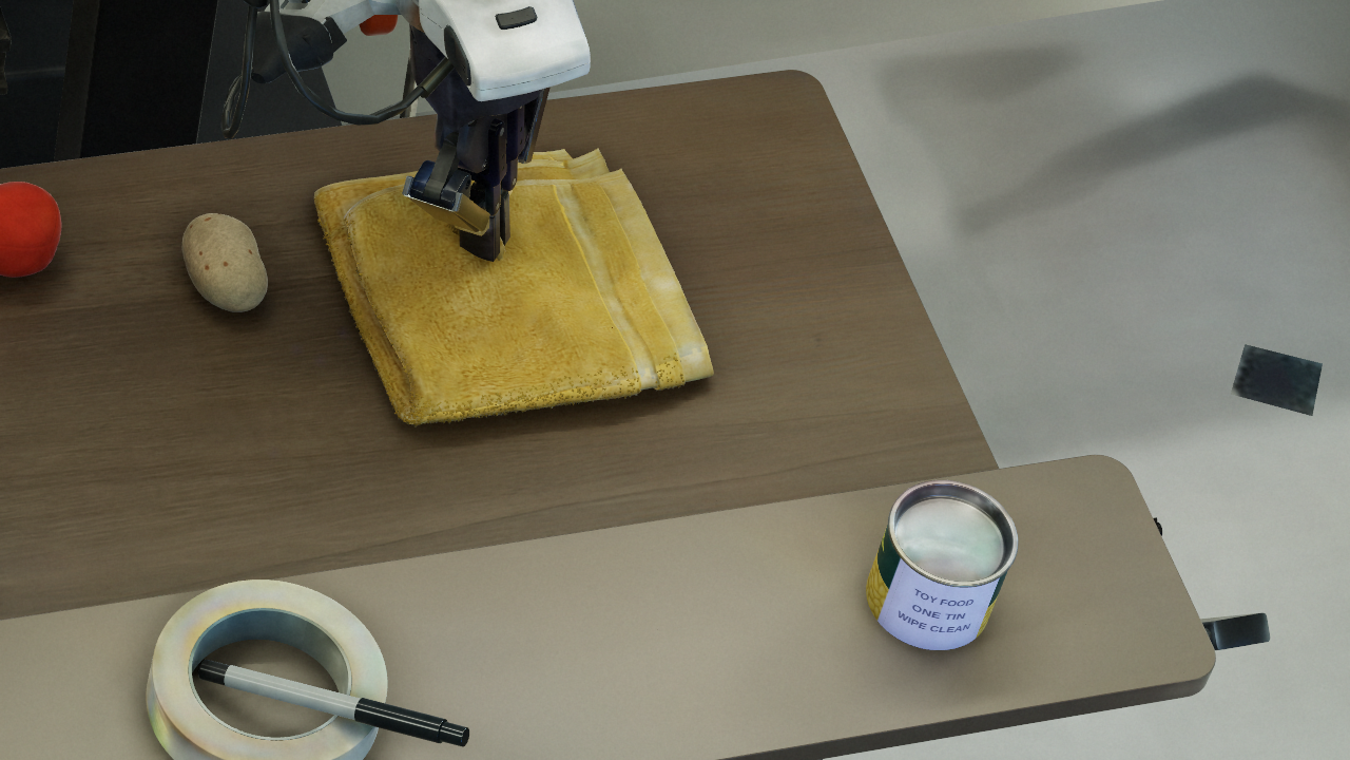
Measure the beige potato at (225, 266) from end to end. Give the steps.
Real size ≈ 5.8 cm
Edges: (207, 214), (241, 312)
Apparent size = √((241 - 207)² + (312 - 214)²) = 104 px
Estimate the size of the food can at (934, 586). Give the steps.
Real size ≈ 8.6 cm
Edges: (915, 646), (969, 484)
Apparent size = √((969 - 915)² + (646 - 484)²) = 171 px
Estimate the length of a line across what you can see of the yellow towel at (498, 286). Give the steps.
Real size ≈ 18.1 cm
Edges: (348, 310), (669, 261)
Apparent size = √((669 - 348)² + (310 - 261)²) = 325 px
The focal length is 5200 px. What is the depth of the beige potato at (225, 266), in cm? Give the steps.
Depth = focal length × real size / apparent size = 5200 × 5.8 / 104 = 290.0 cm
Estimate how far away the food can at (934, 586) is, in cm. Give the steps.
Depth = focal length × real size / apparent size = 5200 × 8.6 / 171 = 261.5 cm
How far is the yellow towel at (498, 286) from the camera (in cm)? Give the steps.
Depth = focal length × real size / apparent size = 5200 × 18.1 / 325 = 289.6 cm
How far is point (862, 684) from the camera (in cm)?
258.5
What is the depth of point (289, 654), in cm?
252.9
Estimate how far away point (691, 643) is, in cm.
258.1
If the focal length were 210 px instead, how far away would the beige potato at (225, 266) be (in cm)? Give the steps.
Depth = focal length × real size / apparent size = 210 × 5.8 / 104 = 11.7 cm
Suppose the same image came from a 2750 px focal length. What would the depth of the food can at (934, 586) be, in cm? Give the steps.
Depth = focal length × real size / apparent size = 2750 × 8.6 / 171 = 138.3 cm
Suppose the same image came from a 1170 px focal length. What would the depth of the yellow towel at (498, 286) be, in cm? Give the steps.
Depth = focal length × real size / apparent size = 1170 × 18.1 / 325 = 65.2 cm
